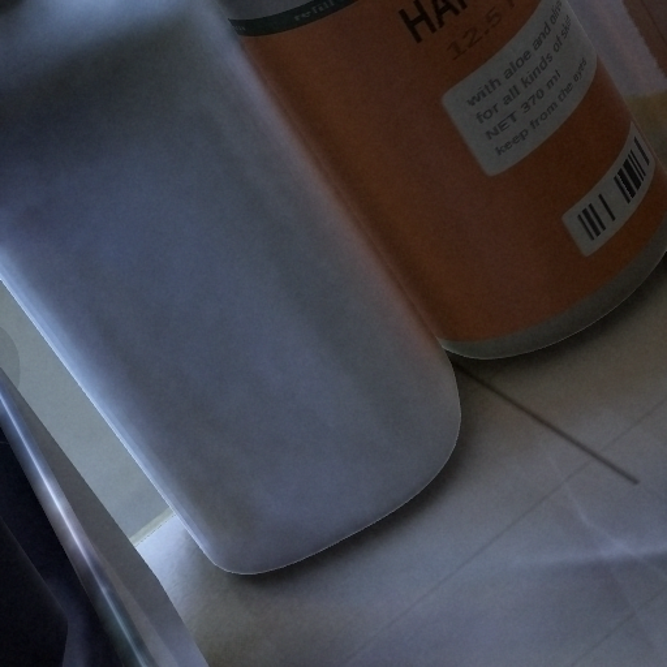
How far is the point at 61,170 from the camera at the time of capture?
517mm

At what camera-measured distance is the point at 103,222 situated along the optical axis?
523 mm

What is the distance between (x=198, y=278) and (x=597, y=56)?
113 mm

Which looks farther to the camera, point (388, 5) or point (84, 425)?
point (84, 425)

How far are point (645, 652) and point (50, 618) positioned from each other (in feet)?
0.37

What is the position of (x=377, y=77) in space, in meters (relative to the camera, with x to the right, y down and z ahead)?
(0.009, -0.054, 0.547)

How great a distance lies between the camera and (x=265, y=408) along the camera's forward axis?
0.55m

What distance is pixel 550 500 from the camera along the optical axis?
0.54 meters

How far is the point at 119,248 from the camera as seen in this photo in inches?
20.71

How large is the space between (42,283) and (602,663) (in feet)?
0.46

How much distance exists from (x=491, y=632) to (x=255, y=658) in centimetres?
6.2

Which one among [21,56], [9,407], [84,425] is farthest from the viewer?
[84,425]

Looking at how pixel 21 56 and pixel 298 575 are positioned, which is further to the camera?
pixel 298 575

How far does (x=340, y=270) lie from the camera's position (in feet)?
1.79

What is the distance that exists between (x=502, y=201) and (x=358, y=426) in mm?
59

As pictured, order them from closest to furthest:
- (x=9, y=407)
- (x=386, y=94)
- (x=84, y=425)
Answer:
1. (x=9, y=407)
2. (x=386, y=94)
3. (x=84, y=425)

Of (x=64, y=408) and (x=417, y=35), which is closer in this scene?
(x=417, y=35)

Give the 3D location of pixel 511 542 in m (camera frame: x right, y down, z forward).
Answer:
(0.037, 0.043, 0.534)

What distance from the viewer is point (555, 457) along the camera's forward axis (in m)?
0.55

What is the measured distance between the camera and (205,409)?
21.48 inches

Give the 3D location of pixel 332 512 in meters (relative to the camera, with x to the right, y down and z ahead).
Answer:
(0.000, 0.039, 0.560)

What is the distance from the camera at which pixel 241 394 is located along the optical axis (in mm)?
544

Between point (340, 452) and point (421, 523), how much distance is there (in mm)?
24
